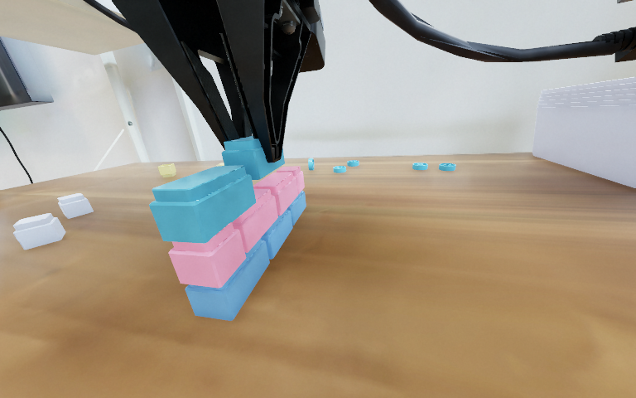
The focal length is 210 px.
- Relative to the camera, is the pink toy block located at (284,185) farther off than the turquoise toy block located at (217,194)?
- yes
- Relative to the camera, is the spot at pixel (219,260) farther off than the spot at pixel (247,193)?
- no
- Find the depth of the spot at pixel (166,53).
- Estimated at 9.1 centimetres.
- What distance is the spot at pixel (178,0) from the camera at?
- 8.8 centimetres.
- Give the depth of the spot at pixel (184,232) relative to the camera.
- 7.7 centimetres, roughly.
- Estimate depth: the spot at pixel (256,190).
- 13.0 centimetres or so.
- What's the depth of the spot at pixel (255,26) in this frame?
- The spot at pixel (255,26) sits about 7.9 centimetres away.
